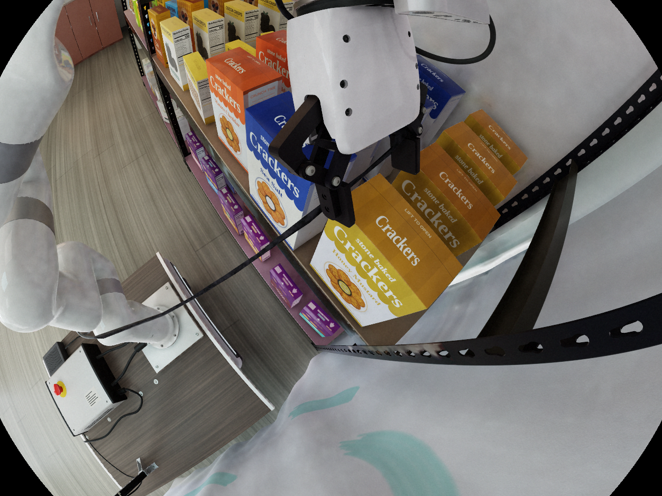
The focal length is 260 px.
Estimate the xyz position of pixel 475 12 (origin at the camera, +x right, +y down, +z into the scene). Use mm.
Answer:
(75, -122, 78)

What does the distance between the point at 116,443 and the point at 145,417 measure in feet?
0.613

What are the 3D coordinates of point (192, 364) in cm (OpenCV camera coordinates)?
(-39.5, 33.4, 60.9)

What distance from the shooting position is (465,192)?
29.8 cm

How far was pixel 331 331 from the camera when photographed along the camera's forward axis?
84.5 centimetres

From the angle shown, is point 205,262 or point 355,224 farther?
point 205,262

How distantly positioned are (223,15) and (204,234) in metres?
0.969

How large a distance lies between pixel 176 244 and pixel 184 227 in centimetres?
9.6

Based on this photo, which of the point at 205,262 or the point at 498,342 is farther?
the point at 205,262

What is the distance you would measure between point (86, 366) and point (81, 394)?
0.100m

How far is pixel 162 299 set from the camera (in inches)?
25.31

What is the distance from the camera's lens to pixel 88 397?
1.354ft

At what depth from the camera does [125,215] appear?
3.573ft

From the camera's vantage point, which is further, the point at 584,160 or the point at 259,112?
the point at 584,160

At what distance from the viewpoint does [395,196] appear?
0.877ft

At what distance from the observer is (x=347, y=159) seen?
6.60 inches

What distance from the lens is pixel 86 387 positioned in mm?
422
